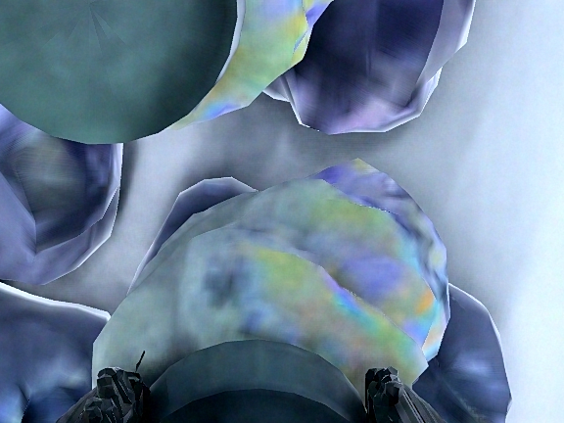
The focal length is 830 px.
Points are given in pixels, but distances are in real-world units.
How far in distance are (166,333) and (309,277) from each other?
19mm

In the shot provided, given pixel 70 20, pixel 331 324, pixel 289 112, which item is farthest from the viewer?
pixel 289 112

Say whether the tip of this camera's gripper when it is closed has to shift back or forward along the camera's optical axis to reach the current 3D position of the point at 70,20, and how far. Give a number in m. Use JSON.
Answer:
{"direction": "back", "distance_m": 0.020}

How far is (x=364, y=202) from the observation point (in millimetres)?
116

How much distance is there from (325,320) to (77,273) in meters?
0.069

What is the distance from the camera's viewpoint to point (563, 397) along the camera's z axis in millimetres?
165

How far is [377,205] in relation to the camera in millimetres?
117

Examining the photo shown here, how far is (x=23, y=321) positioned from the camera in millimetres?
139

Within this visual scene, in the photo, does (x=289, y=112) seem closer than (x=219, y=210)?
No

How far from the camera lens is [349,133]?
0.491 ft

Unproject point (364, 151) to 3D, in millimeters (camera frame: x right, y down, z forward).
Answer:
(15, -11, 151)

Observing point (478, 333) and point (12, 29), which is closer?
point (12, 29)

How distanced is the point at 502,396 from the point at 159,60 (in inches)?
3.41

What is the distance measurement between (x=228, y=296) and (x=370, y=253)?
0.84 inches

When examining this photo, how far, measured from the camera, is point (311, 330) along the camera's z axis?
0.100 metres

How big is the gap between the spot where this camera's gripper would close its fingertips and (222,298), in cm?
1.5

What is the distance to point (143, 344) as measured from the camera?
0.100 meters

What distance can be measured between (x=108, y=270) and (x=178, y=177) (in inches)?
0.88

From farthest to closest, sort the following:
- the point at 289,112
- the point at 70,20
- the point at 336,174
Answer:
1. the point at 289,112
2. the point at 336,174
3. the point at 70,20

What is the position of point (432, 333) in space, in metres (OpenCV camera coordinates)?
(0.021, 0.017, 0.117)

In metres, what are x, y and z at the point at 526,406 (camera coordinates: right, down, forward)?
(0.048, 0.038, 0.165)

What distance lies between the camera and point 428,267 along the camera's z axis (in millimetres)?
117

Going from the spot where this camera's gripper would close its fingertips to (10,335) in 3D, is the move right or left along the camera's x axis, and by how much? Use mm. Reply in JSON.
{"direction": "left", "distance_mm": 42}

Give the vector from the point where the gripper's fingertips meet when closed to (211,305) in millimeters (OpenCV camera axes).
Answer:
(-5, -13, 2)

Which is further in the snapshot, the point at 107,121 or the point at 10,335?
the point at 10,335

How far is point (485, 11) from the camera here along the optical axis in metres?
0.145

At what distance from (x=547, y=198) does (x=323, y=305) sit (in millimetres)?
70
